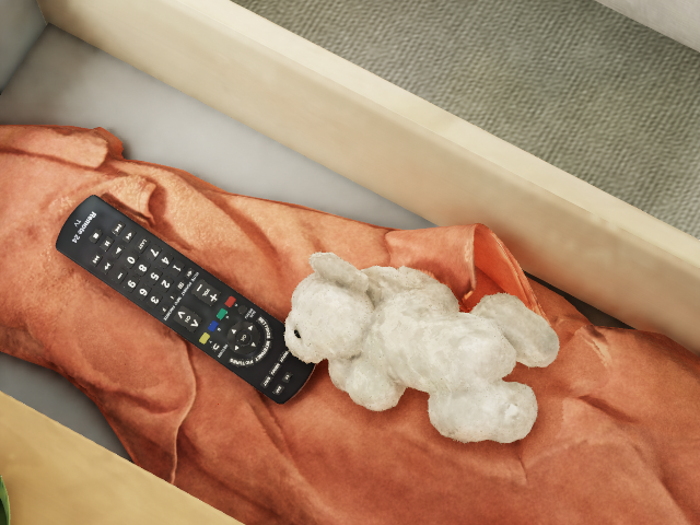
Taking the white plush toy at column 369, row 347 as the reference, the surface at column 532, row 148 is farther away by 67 cm.
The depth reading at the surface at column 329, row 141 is 143 cm.
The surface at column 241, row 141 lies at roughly 149 cm from the camera.
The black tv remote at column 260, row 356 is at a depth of 140 cm.
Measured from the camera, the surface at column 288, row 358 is 140 cm away.
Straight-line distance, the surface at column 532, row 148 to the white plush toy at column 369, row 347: 72 cm.
